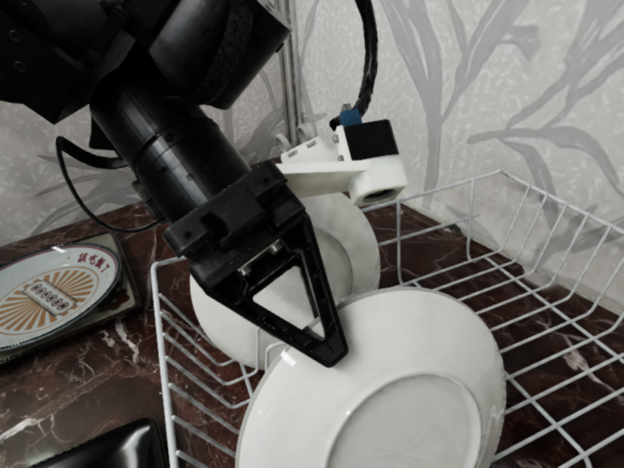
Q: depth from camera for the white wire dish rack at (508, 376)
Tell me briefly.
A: Around 0.356 m.
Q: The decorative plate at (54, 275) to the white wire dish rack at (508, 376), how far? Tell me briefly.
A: My estimate is 0.576 m.
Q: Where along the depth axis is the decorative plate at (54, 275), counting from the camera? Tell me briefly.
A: 0.538 m, roughly.
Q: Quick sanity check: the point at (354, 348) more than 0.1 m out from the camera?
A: Yep.
